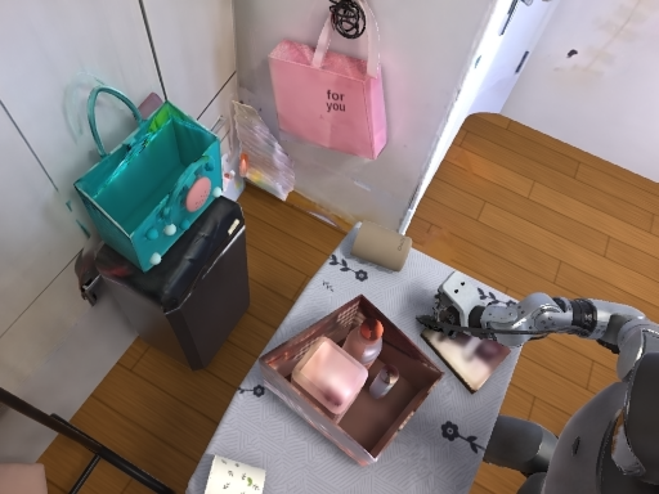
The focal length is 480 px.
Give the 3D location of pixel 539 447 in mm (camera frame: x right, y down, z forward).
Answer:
(390, 371, 896)

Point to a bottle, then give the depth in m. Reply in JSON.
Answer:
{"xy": [368, 349], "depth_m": 0.740}

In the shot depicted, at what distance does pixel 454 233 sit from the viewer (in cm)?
198.8

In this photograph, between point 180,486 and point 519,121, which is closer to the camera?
point 180,486

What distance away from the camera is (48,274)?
1.07 m

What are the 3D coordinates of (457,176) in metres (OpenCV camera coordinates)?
(0.570, -0.312, 2.151)

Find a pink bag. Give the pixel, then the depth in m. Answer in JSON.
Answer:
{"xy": [345, 112], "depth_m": 1.324}

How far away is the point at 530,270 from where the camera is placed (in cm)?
193.4

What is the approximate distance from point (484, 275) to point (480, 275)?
0.052 ft

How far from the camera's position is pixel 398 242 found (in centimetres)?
93.5

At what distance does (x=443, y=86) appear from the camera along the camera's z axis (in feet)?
4.03

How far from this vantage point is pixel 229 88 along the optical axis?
149.6cm

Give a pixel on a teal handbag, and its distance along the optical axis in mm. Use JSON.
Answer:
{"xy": [169, 144], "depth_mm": 1181}

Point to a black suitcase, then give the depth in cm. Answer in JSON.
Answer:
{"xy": [184, 297], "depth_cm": 112.9}

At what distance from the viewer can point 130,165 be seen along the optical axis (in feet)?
3.52

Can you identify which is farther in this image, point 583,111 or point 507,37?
point 583,111

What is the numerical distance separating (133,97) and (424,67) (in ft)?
2.29

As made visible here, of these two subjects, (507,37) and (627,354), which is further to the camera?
(507,37)

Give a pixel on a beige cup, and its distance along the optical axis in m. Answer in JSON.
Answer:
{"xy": [394, 251], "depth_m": 0.930}

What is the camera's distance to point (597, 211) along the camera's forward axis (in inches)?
84.05

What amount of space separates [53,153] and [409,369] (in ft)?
2.56

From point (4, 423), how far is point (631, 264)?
223.3 cm
